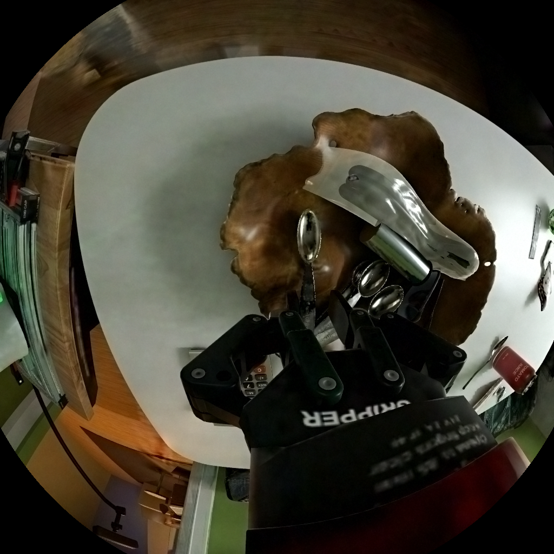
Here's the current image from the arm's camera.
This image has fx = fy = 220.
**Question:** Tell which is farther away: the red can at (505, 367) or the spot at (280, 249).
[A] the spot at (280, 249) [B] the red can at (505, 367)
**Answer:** [B]

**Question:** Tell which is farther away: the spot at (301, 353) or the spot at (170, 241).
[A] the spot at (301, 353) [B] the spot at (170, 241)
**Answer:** [B]

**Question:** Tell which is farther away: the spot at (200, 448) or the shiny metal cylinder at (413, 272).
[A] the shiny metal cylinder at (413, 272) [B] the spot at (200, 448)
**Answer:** [B]

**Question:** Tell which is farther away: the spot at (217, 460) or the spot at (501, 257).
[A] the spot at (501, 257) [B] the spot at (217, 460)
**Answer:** [B]

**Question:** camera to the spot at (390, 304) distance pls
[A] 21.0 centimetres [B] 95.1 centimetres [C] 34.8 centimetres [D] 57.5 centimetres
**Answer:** [A]

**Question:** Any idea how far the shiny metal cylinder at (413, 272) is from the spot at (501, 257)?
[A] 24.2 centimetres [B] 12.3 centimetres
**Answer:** [A]

